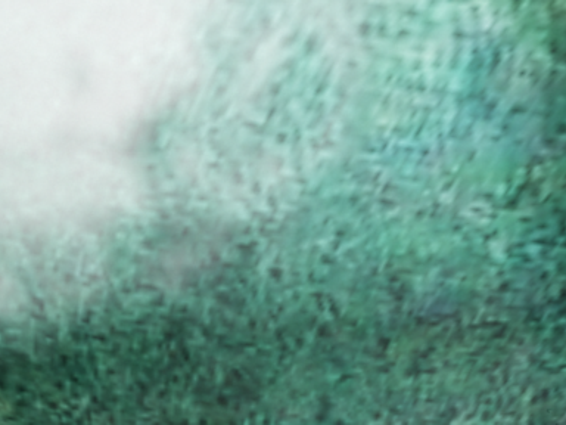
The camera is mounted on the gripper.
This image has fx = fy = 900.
Query: How far from the camera would you say the spot at pixel x=267, y=405 is?
Result: 5.3 cm
Query: What's the depth of the spot at pixel x=207, y=416 in this frame?
Result: 5.4 cm
Query: Give me the depth of the spot at pixel x=298, y=297.
Result: 4.7 cm
Query: distance from camera to the spot at pixel x=264, y=276?
Result: 4.6 cm
Query: Roughly how far is the spot at pixel x=267, y=405 from the spot at pixel x=327, y=412 in the actual scene?
Result: 0.4 cm
Query: Is the separation between the spot at pixel x=314, y=120 and the camera under 2 cm?
Result: No
